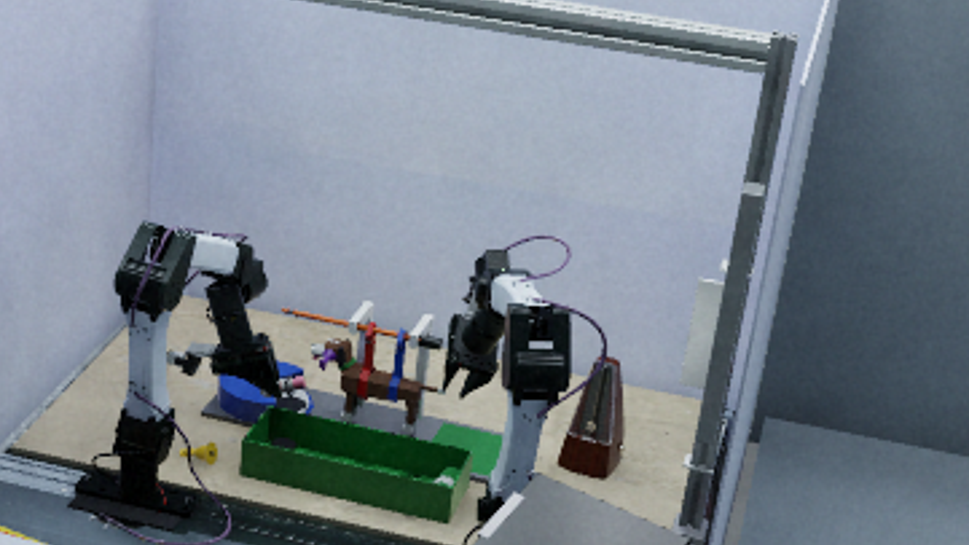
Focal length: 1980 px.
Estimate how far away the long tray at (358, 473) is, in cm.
332.9
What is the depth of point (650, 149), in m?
3.53
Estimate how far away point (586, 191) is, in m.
3.60
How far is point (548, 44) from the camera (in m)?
3.51
